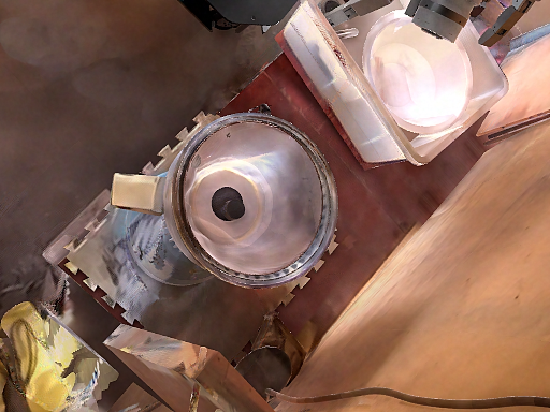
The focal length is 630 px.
<question>Depth to the yellow bag @ (x=52, y=397), please. (Unit: m) Answer in a sentence.</question>
<answer>It's roughly 1.74 m from the lens.</answer>
<question>delta depth the brown box @ (x=192, y=371) vs the brown cord @ (x=431, y=402), in m? Tell me briefly.</question>
<answer>Roughly 0.17 m.</answer>
<question>Check whether the distance from the camera to the large round bowl @ (x=286, y=174) is below 0.6 m.</question>
<answer>no</answer>
<question>between pixel (x=77, y=250) and pixel (x=239, y=284) which is further from camera
Answer in a sentence.</question>
<answer>Pixel (x=77, y=250) is the more distant one.</answer>
<question>Can you tell how far pixel (x=26, y=363) is from the camera, in m? Answer in a sentence.</question>
<answer>The camera is 1.72 m from pixel (x=26, y=363).</answer>
<question>distance from camera to pixel (x=160, y=285), in m? Tell me briefly.</question>
<answer>Maybe 1.62 m.</answer>
<question>Give an estimate of the distance between the brown cord @ (x=431, y=402) and the large round bowl @ (x=286, y=174). (Unit: m) Answer in a sentence.</question>
<answer>I'd say 0.51 m.</answer>
<question>Tell me the distance from the camera to pixel (x=280, y=386). (Unit: m) Answer in a sentence.</question>
<answer>That's 1.59 m.</answer>
